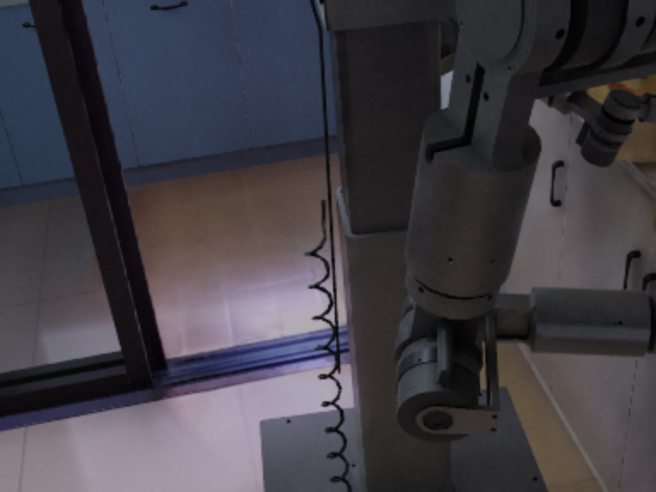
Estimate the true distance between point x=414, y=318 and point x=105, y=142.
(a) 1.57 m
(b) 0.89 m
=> (a)
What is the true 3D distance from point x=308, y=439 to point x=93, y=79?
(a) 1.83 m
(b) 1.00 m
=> (b)
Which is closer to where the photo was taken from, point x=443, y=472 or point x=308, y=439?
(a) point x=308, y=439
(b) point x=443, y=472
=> (b)
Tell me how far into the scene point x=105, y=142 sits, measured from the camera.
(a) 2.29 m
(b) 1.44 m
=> (a)
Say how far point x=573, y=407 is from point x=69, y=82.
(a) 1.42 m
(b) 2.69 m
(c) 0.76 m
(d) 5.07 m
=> (a)
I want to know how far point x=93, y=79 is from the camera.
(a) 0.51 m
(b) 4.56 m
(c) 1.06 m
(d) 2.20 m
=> (d)
